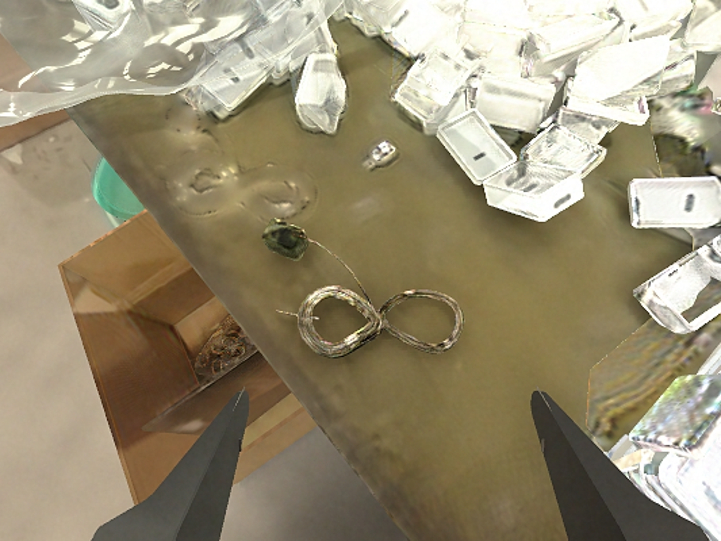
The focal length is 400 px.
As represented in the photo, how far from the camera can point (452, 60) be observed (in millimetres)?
150

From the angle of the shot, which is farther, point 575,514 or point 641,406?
point 641,406

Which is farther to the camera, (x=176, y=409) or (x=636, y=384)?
(x=176, y=409)

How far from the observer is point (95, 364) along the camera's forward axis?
52.7 cm

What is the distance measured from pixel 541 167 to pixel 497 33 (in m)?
0.059

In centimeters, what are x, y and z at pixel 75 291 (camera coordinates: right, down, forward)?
(-40.7, 3.0, 57.4)

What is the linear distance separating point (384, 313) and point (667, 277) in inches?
3.71

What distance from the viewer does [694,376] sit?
104 mm

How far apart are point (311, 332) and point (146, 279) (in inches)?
26.86

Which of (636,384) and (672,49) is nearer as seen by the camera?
(636,384)

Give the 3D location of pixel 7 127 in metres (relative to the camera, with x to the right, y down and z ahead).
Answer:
(-0.888, -0.359, 1.017)

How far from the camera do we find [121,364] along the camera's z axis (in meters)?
0.584

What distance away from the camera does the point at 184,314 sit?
849 millimetres

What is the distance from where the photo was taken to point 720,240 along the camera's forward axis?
4.88 inches

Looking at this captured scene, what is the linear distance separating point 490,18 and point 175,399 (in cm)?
72.0

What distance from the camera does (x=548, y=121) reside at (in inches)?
5.65

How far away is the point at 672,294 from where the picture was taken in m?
0.126
